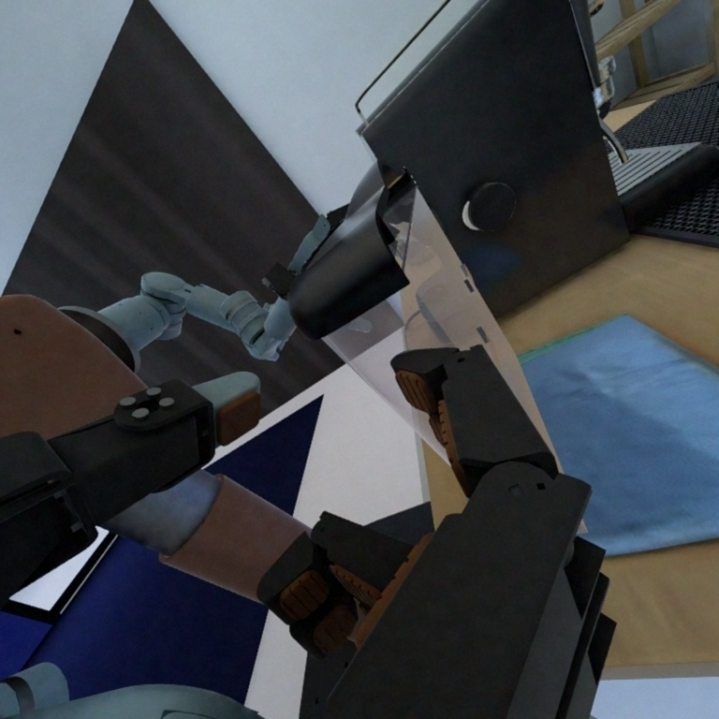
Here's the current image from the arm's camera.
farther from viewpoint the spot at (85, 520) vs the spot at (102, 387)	spot at (102, 387)
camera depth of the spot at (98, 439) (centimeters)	7.8
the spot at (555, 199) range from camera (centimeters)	30.5
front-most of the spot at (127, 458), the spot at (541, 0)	spot at (127, 458)
